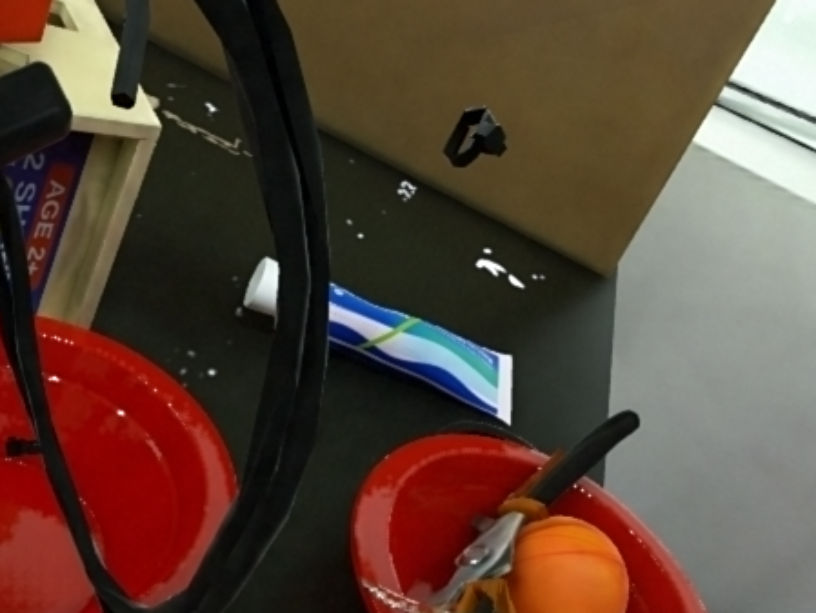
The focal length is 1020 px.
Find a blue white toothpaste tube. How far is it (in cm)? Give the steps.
Pixel: (431, 350)
Edge pixels: (410, 378), (433, 325)
Apparent span = √((433 − 410)² + (378 − 325)²) = 58 px
Real span ≈ 3.4 cm
Distance from the camera = focal length × real span ÷ apparent span = 1020 × 3.4 ÷ 58 = 59.8 cm
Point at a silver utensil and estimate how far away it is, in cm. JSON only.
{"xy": [391, 597], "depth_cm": 34.3}
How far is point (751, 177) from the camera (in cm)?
124.8
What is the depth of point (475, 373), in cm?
61.5
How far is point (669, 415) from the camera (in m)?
1.407
